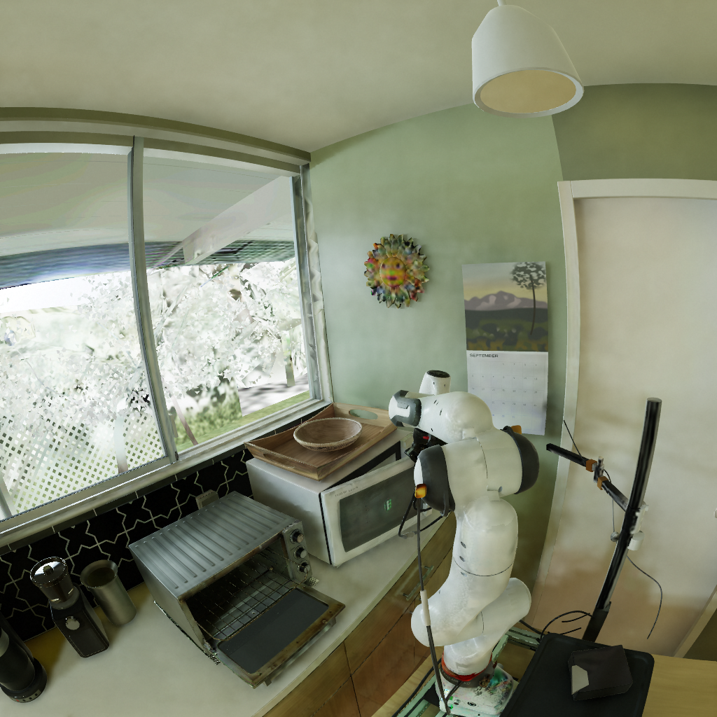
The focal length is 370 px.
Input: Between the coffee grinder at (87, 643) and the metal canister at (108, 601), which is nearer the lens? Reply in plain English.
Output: The coffee grinder is closer.
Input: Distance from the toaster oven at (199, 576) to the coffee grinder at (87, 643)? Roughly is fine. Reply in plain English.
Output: Looks like 0.46 metres.
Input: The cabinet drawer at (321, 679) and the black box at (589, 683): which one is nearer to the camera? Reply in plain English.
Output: That would be the black box.
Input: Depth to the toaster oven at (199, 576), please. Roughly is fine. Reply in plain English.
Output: The camera is 0.72 metres from the toaster oven at (199, 576).
